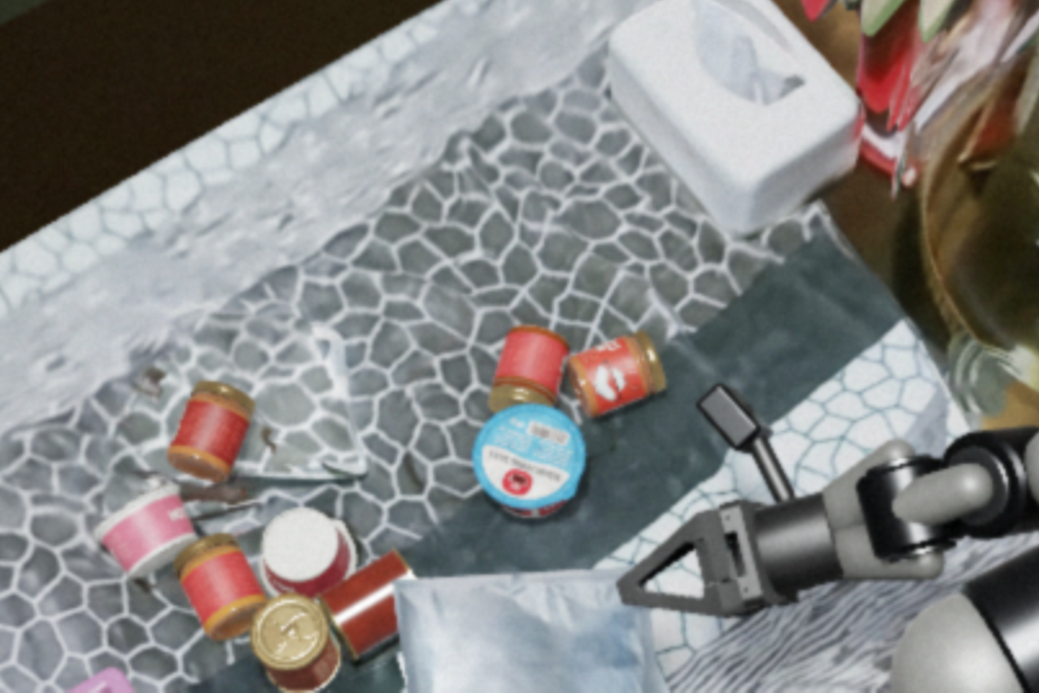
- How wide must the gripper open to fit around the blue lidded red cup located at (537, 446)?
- approx. 0.3 feet
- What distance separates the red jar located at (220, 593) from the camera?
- approx. 4.7 feet
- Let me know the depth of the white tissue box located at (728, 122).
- approx. 5.0 feet
